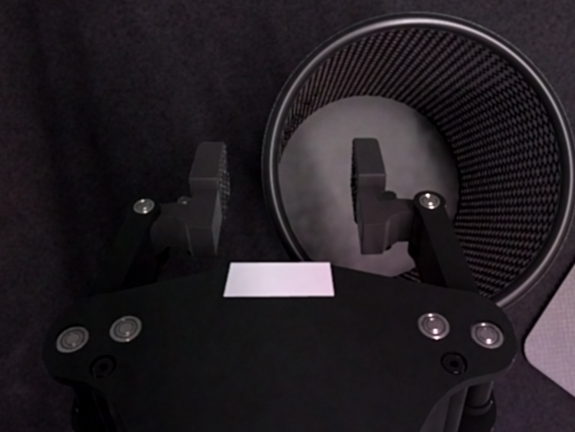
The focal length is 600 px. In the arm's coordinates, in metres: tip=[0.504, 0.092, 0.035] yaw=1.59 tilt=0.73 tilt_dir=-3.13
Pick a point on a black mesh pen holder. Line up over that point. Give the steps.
Black mesh pen holder: at (301, 126)
Where the gripper would land: (292, 182)
Offset right in the image: about 0.003 m
Offset up in the image: about 0.024 m
Image right, in the arm's axes = (cos(yaw), sin(yaw)) = (cos(1.59), sin(1.59)) = (-0.019, 1.000)
Image up, in the arm's axes = (-sin(yaw), cos(yaw)) = (-1.000, -0.019)
Move = offset right * image right + offset up * image up = 0.003 * (-0.019, 1.000) + 0.024 * (-1.000, -0.019) = (-0.024, 0.003) m
Target = tip + move = (0.504, 0.092) + (-0.024, 0.003) = (0.480, 0.095) m
Length of the move = sqrt((-0.024)^2 + 0.003^2) = 0.024 m
Lined up to begin with (within 0.02 m)? 0.024 >= 0.02, so no
